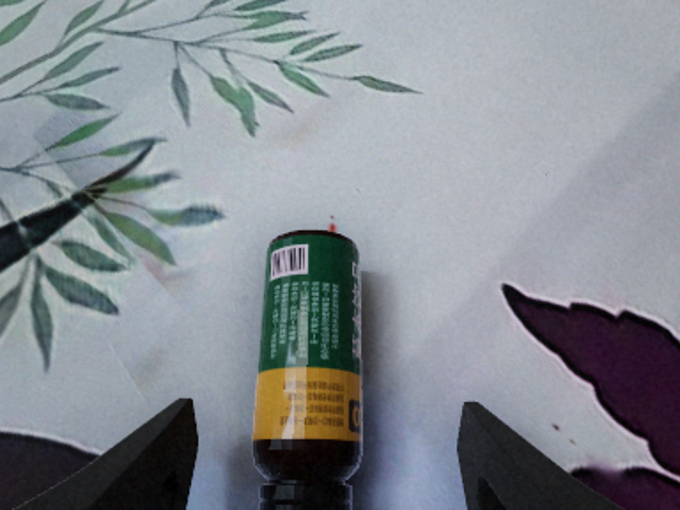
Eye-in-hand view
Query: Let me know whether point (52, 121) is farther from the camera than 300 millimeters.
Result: No.
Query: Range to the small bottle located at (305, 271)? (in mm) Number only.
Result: 113
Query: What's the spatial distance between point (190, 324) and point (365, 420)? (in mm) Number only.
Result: 54
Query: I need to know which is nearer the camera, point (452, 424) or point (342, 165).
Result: point (452, 424)
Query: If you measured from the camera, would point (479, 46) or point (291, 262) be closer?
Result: point (291, 262)
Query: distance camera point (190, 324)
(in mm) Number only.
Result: 133
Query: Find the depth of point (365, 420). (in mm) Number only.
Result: 122
